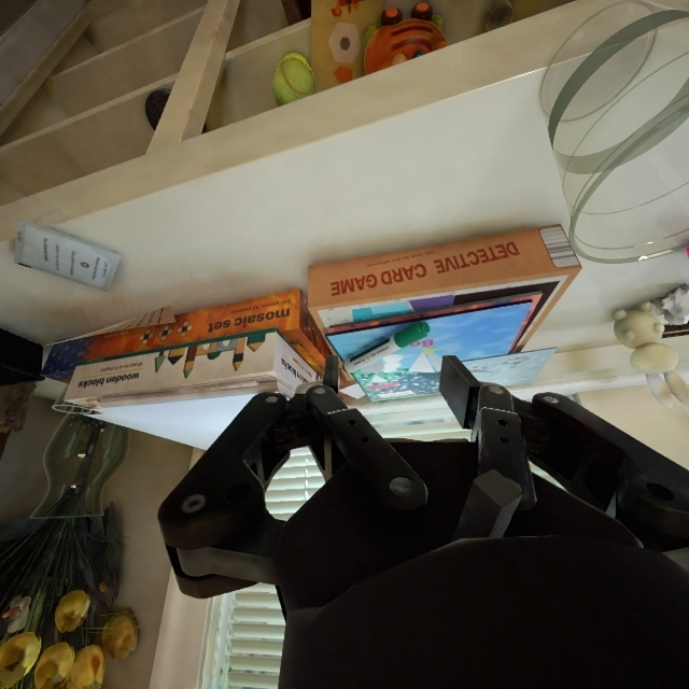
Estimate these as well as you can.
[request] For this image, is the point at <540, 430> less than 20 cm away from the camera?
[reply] Yes
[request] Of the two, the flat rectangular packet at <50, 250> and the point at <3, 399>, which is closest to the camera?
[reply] flat rectangular packet at <50, 250>
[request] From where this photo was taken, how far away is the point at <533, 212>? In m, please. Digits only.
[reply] 0.265
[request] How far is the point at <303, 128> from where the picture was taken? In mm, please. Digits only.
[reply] 217
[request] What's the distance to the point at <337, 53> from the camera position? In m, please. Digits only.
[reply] 0.460
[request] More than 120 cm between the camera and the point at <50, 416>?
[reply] No
